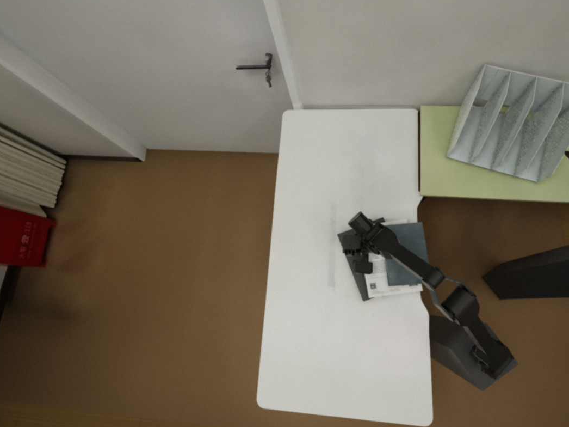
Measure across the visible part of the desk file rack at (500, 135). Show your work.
Physical span ≈ 34.8 cm
Opposite edges: (506, 174), (533, 75)
Span in the image = sqrt((533 - 506)^2 + (174 - 75)^2) = 103 px
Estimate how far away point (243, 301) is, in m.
1.929
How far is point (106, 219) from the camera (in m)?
2.192
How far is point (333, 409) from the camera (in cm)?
109.5
